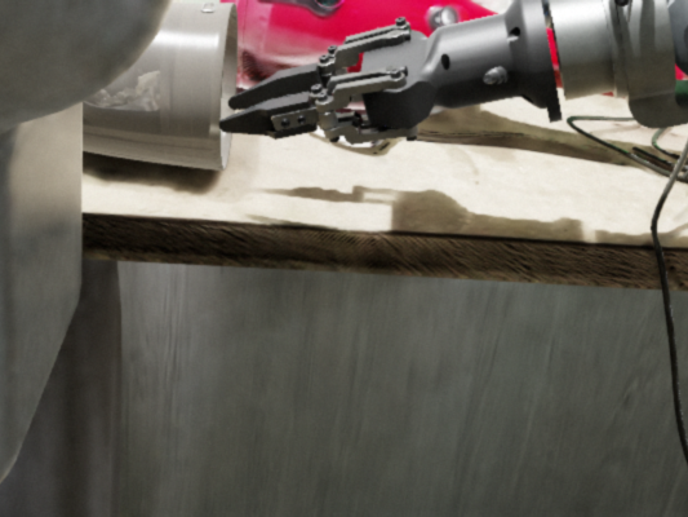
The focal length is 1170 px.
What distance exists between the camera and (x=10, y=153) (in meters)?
0.308

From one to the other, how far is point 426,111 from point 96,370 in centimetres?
42.8

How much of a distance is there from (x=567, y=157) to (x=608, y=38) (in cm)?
23.1

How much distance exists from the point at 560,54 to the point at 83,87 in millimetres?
432

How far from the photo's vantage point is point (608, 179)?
84.1cm

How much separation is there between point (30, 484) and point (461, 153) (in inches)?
16.74

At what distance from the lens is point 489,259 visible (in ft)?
2.492

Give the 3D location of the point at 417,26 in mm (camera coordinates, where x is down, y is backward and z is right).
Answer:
(-162, -815, 51)

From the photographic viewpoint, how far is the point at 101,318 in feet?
3.233

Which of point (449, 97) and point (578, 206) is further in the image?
point (578, 206)

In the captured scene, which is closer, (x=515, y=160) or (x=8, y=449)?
(x=8, y=449)

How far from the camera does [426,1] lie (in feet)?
2.693

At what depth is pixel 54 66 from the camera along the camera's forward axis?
0.243m

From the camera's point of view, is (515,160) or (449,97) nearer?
(449,97)

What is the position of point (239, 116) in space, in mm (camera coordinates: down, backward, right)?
(-84, -697, -62)

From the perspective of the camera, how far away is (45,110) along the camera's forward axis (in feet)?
0.856

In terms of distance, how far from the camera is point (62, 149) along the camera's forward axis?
0.373m
